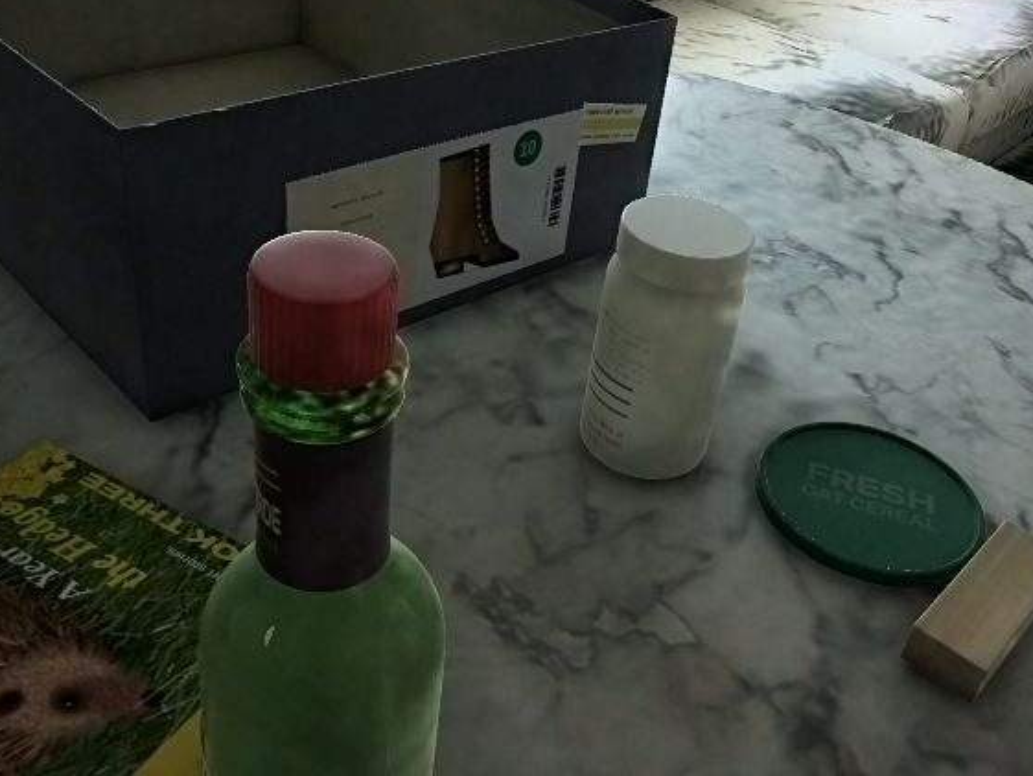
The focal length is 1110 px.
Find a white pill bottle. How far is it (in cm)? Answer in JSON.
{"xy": [678, 395], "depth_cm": 39.1}
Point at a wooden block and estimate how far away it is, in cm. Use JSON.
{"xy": [971, 634], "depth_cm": 34.8}
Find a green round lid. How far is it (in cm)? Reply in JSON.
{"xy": [893, 533], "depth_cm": 40.0}
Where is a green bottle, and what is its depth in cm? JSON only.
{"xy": [323, 697], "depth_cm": 19.9}
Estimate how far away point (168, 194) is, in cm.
36.6
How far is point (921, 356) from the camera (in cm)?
51.2
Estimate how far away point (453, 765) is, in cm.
30.5
